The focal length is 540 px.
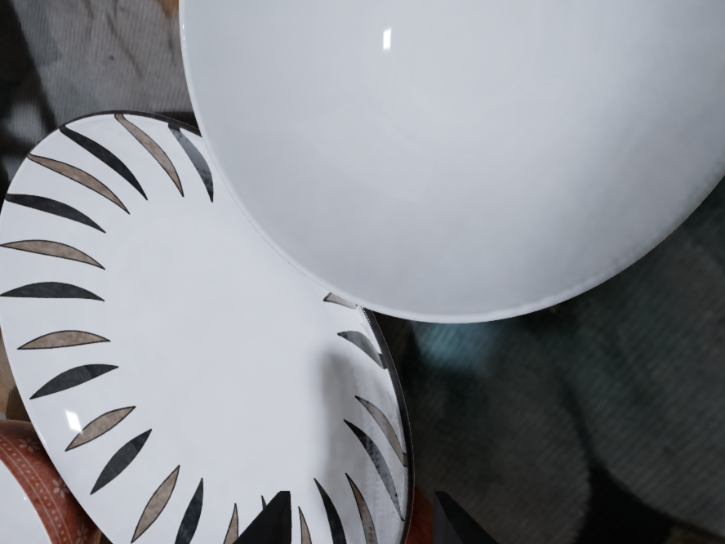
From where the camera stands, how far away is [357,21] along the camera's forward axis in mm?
138

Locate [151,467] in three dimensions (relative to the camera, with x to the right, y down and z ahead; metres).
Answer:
(-0.097, 0.090, 0.247)

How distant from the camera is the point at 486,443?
16.9 centimetres

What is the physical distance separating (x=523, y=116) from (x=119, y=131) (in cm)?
12.3

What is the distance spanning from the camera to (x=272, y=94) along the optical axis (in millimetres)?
135

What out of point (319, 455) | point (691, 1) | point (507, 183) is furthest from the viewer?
point (319, 455)

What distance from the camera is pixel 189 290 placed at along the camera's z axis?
206 mm

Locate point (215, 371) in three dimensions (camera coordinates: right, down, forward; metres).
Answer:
(-0.058, 0.039, 0.211)

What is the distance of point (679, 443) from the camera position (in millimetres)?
141

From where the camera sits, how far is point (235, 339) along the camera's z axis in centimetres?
20.1

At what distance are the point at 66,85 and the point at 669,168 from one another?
0.722ft

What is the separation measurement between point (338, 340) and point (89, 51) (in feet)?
0.482

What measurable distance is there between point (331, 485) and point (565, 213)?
0.133 m

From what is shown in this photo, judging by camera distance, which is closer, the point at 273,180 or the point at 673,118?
the point at 673,118

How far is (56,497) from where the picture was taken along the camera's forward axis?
0.789 ft

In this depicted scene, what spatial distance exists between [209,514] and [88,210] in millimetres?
138

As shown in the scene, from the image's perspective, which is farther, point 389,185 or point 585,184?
point 389,185

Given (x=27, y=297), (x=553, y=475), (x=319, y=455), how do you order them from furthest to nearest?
(x=27, y=297), (x=319, y=455), (x=553, y=475)

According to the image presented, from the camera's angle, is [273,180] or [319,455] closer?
[273,180]

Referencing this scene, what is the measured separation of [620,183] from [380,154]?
0.060 metres

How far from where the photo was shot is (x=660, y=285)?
13.3cm

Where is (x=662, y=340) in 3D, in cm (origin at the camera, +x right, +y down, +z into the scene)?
(7.5, 1.7, 13.7)

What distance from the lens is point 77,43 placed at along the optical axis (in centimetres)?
20.8
